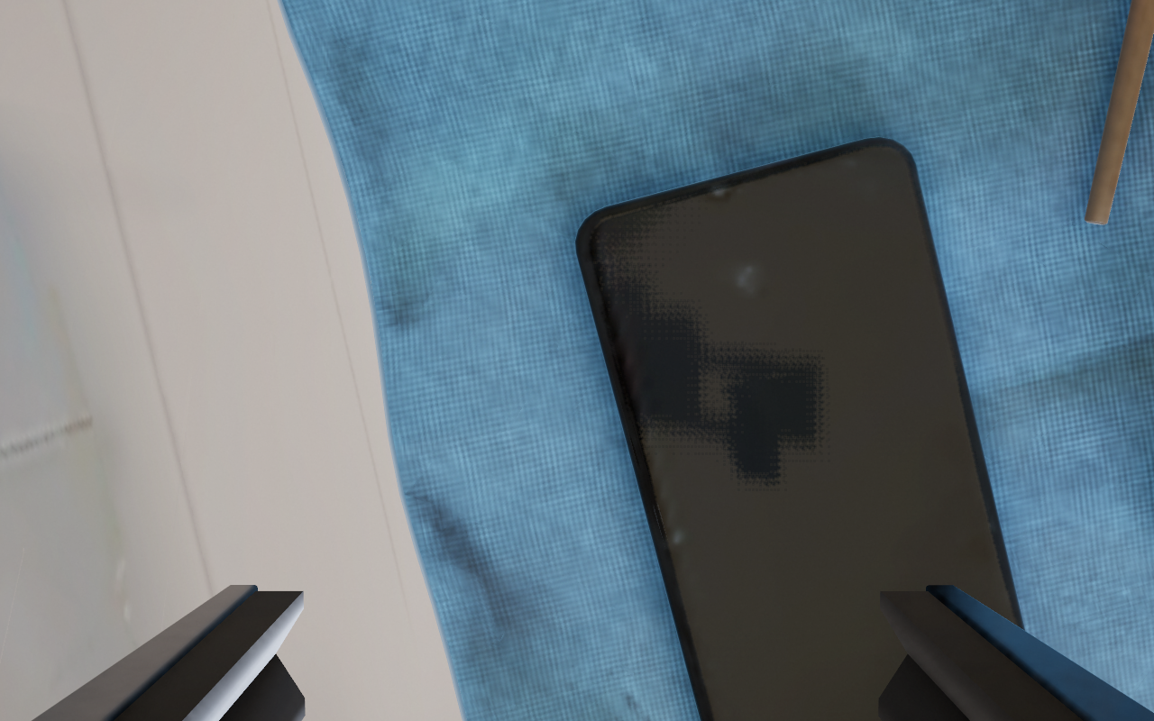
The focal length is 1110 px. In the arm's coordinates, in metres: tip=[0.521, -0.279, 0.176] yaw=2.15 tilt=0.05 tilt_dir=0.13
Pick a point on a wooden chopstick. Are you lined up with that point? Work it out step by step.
Wooden chopstick: at (1101, 187)
Where the gripper would land: (594, 505)
Error right in the image ≈ 0.119 m
Error up in the image ≈ 0.078 m
Image right, in the arm's axes = (cos(yaw), sin(yaw)) = (cos(2.15), sin(2.15)) = (-0.547, 0.837)
Image up, in the arm's axes = (-sin(yaw), cos(yaw)) = (-0.837, -0.547)
Move = error right * image right + error up * image up = 0.119 * (-0.547, 0.837) + 0.078 * (-0.837, -0.547) = (-0.130, 0.057) m
New position = tip + move = (0.521, -0.279) + (-0.130, 0.057) = (0.391, -0.222) m
Length of the move = sqrt((-0.130)^2 + 0.057^2) = 0.142 m
Lined up (within 0.02 m)? 0.142 >= 0.02, so no
